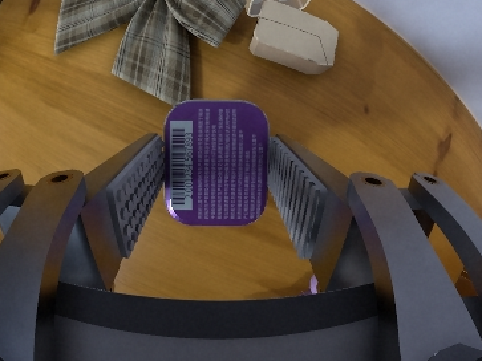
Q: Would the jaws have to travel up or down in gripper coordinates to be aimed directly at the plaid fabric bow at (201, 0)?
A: up
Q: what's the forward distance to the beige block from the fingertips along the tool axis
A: 1.9 inches
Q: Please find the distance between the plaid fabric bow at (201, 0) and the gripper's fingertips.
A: 4.0 inches
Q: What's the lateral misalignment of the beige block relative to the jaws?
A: right: 1.8 inches
